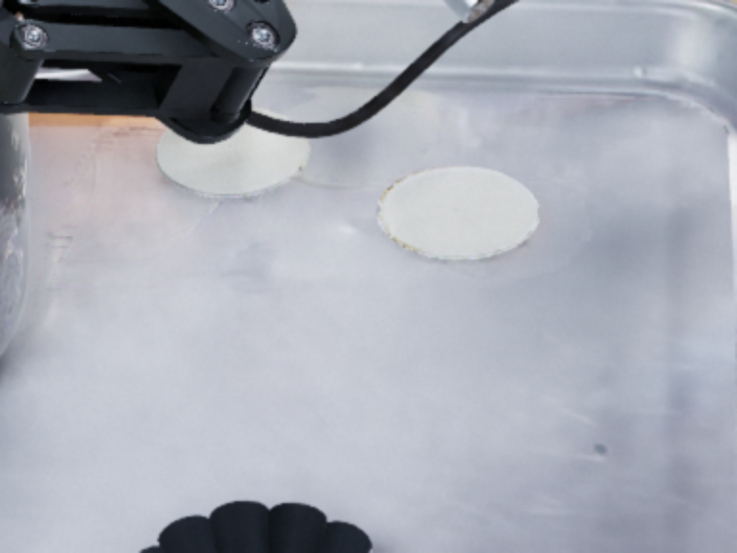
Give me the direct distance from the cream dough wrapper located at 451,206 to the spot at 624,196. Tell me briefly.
Looks like 2.0 inches.
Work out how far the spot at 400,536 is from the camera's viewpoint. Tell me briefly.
That's 28.4 inches.
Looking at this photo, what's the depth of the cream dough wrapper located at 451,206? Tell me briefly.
It's about 32.6 inches away.
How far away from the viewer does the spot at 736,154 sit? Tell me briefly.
I'd estimate 33.4 inches.
